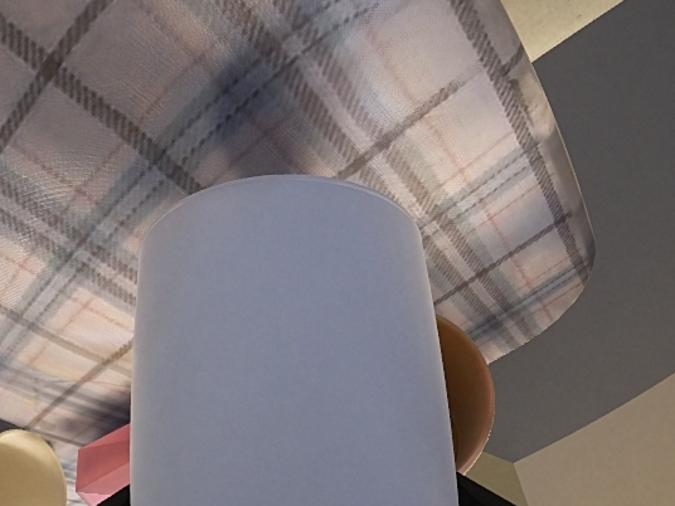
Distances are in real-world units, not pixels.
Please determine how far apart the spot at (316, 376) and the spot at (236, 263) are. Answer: approximately 2.4 centimetres
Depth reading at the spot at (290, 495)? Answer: approximately 6.3 centimetres
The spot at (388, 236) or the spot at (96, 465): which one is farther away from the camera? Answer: the spot at (96, 465)
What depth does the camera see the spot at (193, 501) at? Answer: approximately 6.4 centimetres
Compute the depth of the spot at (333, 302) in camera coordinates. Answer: approximately 8.0 centimetres
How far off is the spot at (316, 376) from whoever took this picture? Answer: approximately 7.3 centimetres
